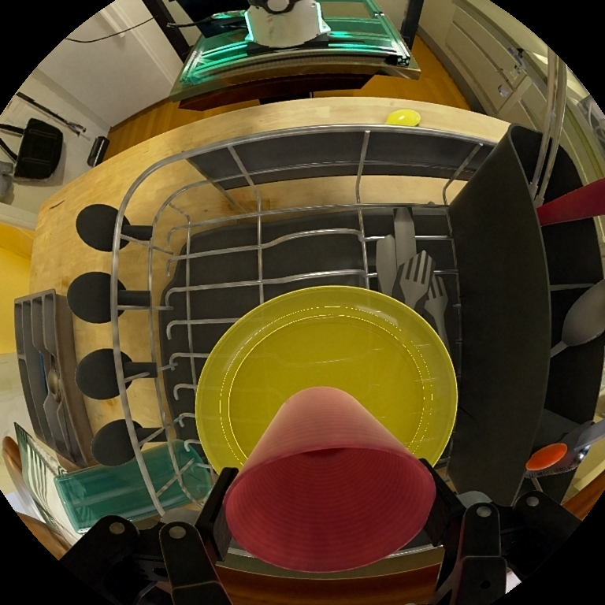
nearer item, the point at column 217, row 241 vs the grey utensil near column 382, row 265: the grey utensil near column 382, row 265
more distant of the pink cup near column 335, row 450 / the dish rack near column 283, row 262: the dish rack
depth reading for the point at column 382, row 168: 177 mm
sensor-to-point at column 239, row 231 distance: 242 mm
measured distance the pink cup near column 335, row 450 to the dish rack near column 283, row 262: 171 mm
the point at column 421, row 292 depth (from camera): 181 mm
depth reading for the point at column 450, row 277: 218 mm
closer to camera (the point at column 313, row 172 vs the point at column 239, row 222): the point at column 313, row 172
